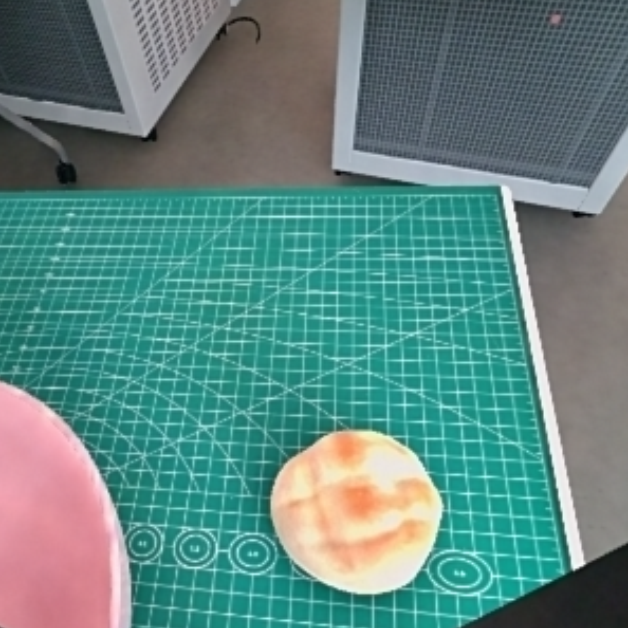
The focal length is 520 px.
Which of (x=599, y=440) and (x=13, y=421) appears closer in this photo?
(x=13, y=421)

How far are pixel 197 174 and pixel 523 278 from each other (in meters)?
1.30

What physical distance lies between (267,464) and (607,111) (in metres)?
1.16

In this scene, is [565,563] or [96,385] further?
[96,385]

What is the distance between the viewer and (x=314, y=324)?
0.34 metres

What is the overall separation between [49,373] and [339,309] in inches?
7.67

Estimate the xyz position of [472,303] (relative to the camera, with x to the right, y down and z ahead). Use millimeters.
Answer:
(98, -4, 350)

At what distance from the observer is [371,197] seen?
40.5 cm

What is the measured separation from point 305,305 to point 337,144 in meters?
1.11

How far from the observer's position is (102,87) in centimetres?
144.1

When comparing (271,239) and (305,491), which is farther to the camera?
(271,239)

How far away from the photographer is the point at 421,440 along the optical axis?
11.63 inches

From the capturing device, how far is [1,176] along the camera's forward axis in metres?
1.52

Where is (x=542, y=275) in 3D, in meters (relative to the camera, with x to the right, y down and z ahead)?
(0.515, -0.078, 1.302)

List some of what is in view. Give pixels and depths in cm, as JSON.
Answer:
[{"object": "light brown bread", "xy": [335, 531], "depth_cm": 22.4}]

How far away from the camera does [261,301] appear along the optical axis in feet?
1.15

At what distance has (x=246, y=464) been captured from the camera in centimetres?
28.4

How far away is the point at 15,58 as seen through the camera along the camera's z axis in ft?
4.72
